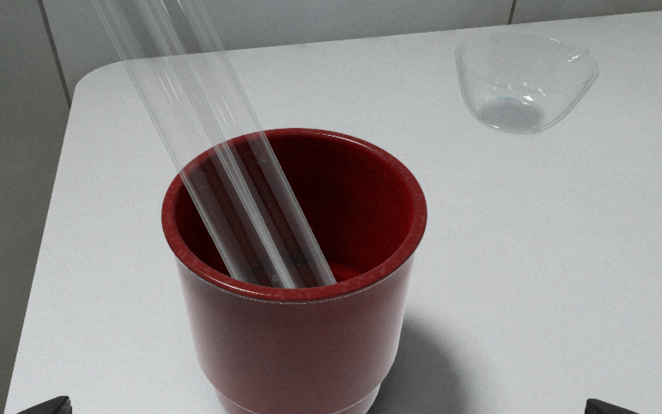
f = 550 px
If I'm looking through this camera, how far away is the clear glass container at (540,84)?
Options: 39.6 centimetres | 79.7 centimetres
39.6 centimetres
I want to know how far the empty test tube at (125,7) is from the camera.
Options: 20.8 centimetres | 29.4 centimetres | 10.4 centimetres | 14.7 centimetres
14.7 centimetres
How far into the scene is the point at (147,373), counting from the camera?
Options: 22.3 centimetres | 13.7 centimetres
22.3 centimetres
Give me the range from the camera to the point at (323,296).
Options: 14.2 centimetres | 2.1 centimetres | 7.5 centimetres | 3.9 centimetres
14.2 centimetres
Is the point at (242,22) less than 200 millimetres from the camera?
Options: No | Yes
No
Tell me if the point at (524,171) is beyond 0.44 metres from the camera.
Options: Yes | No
No
